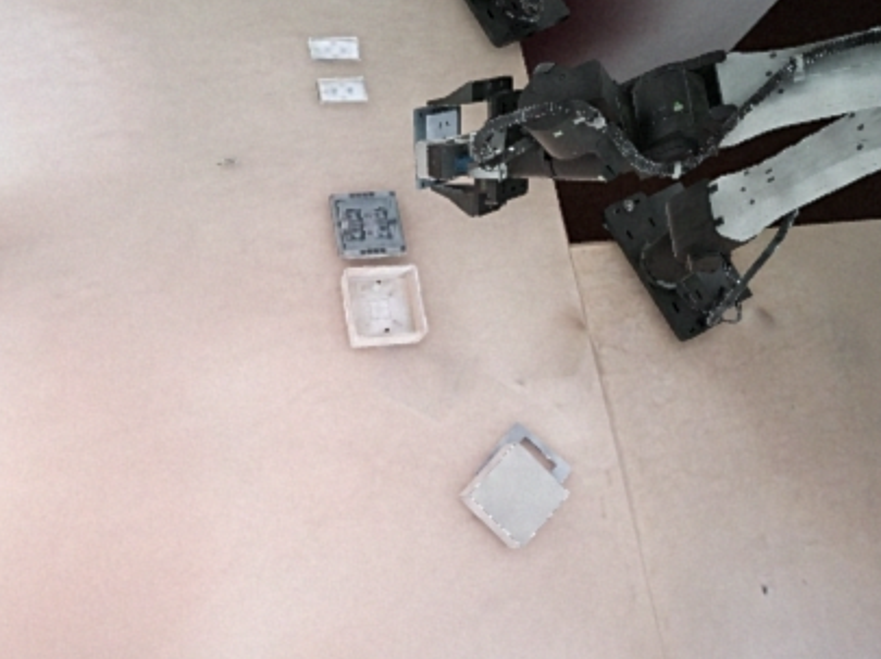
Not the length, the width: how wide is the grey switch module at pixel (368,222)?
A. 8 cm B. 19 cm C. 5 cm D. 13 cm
A. 8 cm
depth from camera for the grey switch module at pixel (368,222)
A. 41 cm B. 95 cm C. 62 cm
B. 95 cm
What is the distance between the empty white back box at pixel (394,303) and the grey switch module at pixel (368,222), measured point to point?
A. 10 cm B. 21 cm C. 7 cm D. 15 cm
A. 10 cm
